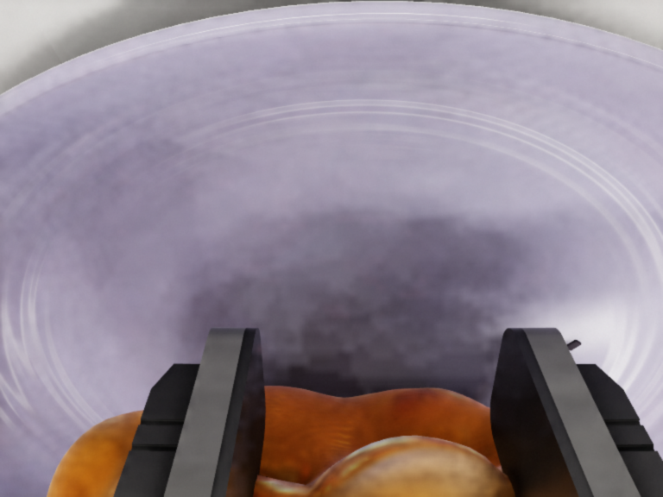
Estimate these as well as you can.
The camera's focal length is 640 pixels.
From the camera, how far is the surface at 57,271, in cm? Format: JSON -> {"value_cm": 13.3}
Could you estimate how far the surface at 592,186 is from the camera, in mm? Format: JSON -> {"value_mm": 118}
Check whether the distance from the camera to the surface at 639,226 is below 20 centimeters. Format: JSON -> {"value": true}
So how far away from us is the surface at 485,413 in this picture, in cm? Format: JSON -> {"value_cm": 13.5}
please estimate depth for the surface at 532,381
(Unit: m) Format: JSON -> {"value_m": 0.083}
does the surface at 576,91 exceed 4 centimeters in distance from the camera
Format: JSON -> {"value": true}
